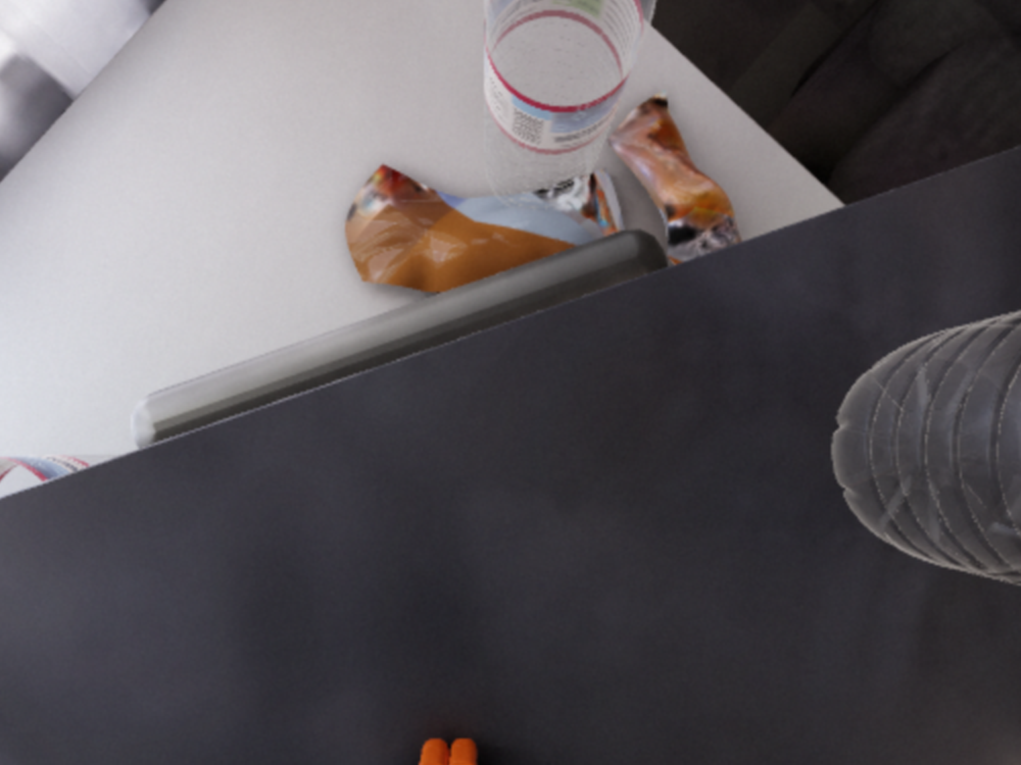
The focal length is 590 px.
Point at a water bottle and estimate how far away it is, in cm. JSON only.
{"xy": [576, 68], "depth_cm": 21.9}
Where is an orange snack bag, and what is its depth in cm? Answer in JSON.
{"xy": [646, 147], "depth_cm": 34.8}
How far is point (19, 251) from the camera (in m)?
0.37
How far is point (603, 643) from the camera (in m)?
0.17
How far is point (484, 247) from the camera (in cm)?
34.0
